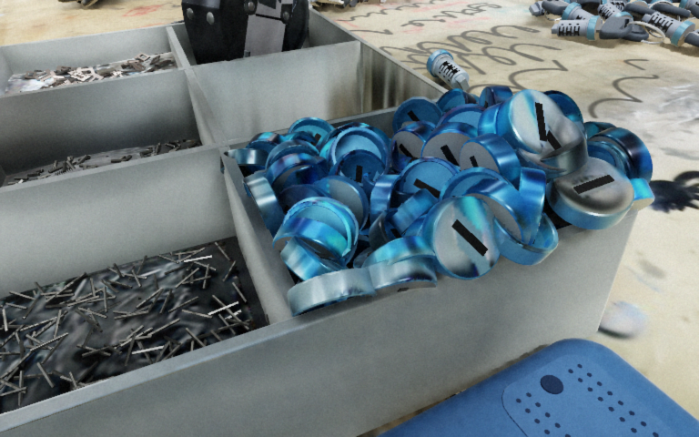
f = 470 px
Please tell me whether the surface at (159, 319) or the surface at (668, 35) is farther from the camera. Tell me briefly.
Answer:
The surface at (668, 35).
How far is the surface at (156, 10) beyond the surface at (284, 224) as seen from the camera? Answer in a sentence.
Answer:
It's 390 mm farther away.
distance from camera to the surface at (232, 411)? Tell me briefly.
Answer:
Approximately 92 mm.
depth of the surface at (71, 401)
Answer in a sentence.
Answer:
That's 77 mm.
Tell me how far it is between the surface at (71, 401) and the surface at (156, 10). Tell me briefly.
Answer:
Roughly 510 mm.
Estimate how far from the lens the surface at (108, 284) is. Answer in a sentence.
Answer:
The depth is 145 mm.
